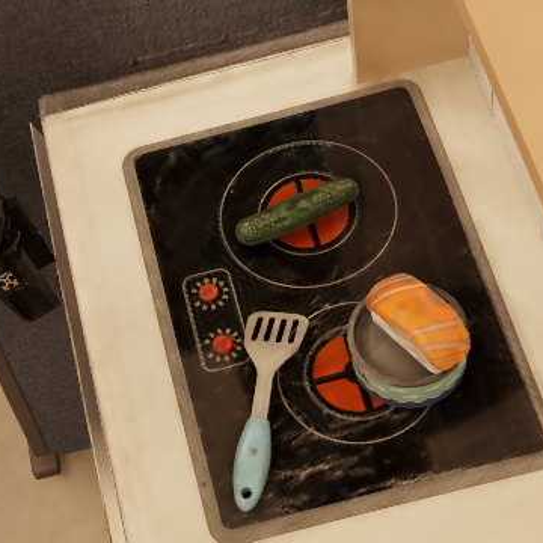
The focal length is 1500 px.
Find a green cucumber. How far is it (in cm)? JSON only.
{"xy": [248, 233], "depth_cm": 89.6}
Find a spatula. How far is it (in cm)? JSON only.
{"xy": [249, 445], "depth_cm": 82.7}
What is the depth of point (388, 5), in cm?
90.8
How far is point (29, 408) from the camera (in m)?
1.54
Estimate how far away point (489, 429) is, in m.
0.82
